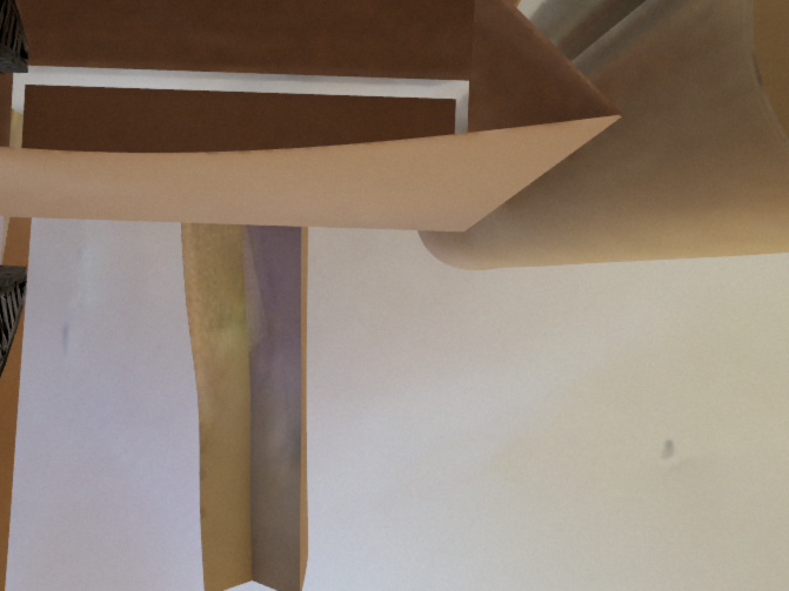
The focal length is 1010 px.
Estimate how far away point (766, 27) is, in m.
0.194
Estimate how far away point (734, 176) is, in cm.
22.5
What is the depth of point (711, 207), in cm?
25.1
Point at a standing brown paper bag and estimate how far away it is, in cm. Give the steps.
Pixel: (262, 347)
Edge pixels: (197, 406), (306, 406)
Apparent size = 306 - 197 = 109 px
Physical size ≈ 6.2 cm
Depth = focal length * physical size / apparent size = 1010 * 6.2 / 109 = 57.4 cm
